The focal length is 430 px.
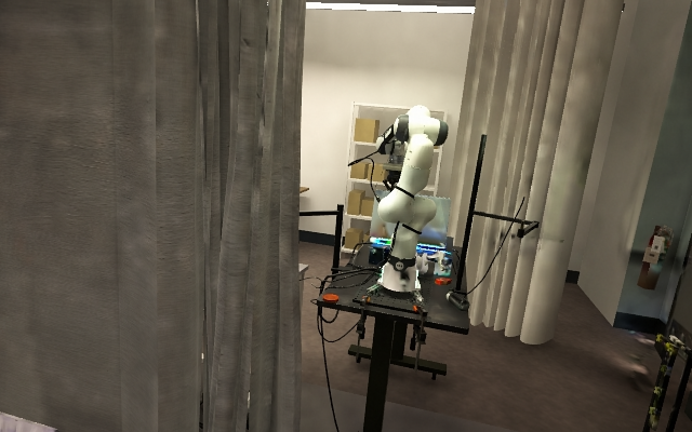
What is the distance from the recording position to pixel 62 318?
1565 millimetres

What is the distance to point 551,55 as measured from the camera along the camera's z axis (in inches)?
116.72

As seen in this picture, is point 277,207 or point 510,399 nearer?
point 277,207

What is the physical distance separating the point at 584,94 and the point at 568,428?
207.1 cm

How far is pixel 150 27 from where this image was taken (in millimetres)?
1182

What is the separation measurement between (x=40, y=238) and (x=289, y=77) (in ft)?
3.62

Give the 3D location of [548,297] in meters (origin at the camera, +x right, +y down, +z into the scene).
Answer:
(1.495, 0.602, 3.134)

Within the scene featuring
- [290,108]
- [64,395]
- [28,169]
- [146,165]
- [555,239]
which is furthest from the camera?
[555,239]

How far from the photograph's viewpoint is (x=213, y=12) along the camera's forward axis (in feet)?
3.77

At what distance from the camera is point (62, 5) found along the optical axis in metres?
1.33

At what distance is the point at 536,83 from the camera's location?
3.06 metres

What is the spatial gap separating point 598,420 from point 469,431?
82.6 centimetres

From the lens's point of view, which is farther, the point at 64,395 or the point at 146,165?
the point at 64,395

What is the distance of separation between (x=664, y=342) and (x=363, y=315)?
5.272 feet

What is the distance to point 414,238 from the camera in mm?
1736

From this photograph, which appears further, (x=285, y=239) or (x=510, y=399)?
(x=510, y=399)

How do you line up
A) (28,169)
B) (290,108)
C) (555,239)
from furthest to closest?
1. (555,239)
2. (28,169)
3. (290,108)

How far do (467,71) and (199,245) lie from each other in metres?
2.57

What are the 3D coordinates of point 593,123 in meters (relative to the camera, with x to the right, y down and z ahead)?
(1.705, -0.638, 2.933)

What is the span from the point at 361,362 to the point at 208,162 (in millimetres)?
2038

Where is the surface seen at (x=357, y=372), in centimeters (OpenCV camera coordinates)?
(7.3, 100.9, 274.6)

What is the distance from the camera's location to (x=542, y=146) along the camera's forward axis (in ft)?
9.78

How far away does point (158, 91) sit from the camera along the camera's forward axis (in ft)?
3.87
